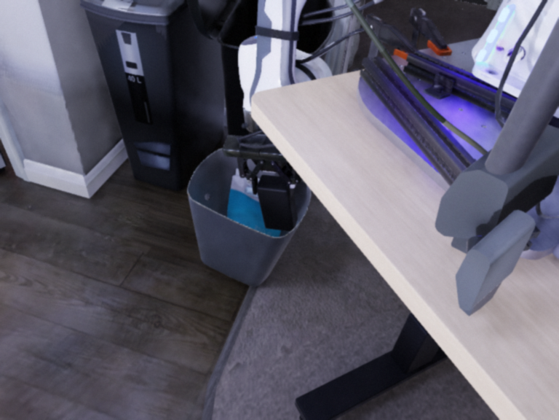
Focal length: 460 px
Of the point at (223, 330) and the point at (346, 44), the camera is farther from the point at (346, 44).
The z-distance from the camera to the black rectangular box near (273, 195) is 1044 mm.
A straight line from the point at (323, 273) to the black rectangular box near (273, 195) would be 387 mm long.
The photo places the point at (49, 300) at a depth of 1208 mm.
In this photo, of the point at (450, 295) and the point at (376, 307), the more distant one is the point at (376, 307).
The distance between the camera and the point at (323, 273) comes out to 1334 mm.
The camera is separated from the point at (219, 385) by 1078 mm.
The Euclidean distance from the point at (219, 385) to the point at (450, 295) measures 816 mm.
